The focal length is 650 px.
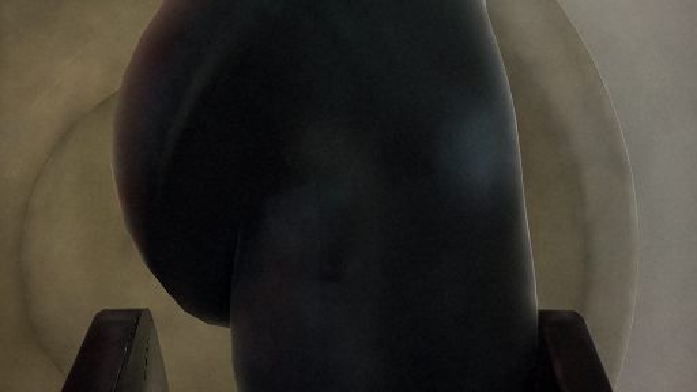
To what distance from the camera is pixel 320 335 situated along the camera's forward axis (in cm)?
7.0

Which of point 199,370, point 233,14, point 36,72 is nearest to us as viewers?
point 233,14

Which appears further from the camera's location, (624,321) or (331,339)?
(624,321)

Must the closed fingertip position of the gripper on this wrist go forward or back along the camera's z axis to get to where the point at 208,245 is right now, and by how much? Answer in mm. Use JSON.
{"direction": "back", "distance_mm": 20}

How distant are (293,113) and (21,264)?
0.337 ft

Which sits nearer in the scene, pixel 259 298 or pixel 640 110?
pixel 259 298

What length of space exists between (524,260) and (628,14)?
115mm

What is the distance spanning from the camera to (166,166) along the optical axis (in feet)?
0.218

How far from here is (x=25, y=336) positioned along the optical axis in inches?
5.59

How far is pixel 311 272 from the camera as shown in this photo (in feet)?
0.231

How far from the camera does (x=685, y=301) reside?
0.176 metres

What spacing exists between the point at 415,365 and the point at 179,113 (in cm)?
3.6

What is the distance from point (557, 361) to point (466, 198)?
0.086 ft

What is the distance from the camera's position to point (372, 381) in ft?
0.230

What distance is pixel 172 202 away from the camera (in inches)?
2.73

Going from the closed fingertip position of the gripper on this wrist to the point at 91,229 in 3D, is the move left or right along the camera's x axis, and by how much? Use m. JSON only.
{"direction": "left", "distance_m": 0.054}

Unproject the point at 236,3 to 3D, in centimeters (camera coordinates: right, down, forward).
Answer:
(-1.1, -1.8, 6.3)

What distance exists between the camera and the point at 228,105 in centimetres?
6.5

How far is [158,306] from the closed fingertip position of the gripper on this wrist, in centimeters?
6.5

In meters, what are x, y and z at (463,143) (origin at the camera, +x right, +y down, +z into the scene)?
(0.012, -0.006, 0.070)

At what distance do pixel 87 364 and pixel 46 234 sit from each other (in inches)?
2.82

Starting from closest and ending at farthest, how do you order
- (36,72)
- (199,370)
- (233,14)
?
(233,14) < (36,72) < (199,370)

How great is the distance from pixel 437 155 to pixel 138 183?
0.104ft

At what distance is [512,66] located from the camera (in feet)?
0.407

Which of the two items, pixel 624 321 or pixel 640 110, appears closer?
pixel 624 321

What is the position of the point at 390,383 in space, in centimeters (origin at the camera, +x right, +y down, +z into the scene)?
(0.4, 2.0, 7.0)

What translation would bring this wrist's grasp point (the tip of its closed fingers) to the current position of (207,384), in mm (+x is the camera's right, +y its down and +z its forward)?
(-31, 23, 54)
